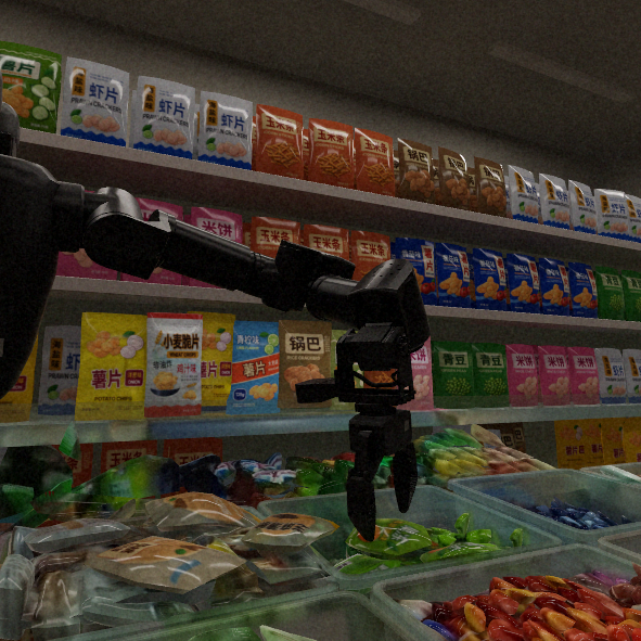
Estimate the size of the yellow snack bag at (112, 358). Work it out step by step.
Actual span: about 22.9 cm
Edge pixels: (110, 402), (115, 313)
Apparent span = sqrt((115 - 110)^2 + (402 - 313)^2) = 89 px
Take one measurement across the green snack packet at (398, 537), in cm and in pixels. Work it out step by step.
Actual span: about 10.9 cm
Edge pixels: (348, 537), (429, 537)
Apparent span = 429 - 348 = 81 px
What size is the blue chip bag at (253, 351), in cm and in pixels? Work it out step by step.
Actual span: about 22.9 cm
Edge pixels: (252, 399), (255, 321)
Apparent span = sqrt((255 - 252)^2 + (399 - 321)^2) = 78 px
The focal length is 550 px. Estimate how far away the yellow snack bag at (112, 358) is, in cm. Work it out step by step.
Distance = focal length * actual span / apparent span = 550 * 22.9 / 89 = 141.5 cm
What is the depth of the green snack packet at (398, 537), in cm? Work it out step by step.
Distance = focal length * actual span / apparent span = 550 * 10.9 / 81 = 74.0 cm
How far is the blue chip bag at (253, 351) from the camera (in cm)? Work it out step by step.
Distance = focal length * actual span / apparent span = 550 * 22.9 / 78 = 161.5 cm
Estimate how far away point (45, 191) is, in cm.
76.7
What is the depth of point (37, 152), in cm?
140.3
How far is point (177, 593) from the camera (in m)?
0.47
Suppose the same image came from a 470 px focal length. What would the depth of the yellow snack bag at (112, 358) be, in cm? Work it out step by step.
Distance = focal length * actual span / apparent span = 470 * 22.9 / 89 = 120.9 cm
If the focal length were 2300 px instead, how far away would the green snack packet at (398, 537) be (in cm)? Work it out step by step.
Distance = focal length * actual span / apparent span = 2300 * 10.9 / 81 = 309.5 cm
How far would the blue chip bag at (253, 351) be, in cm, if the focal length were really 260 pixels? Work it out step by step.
Distance = focal length * actual span / apparent span = 260 * 22.9 / 78 = 76.3 cm
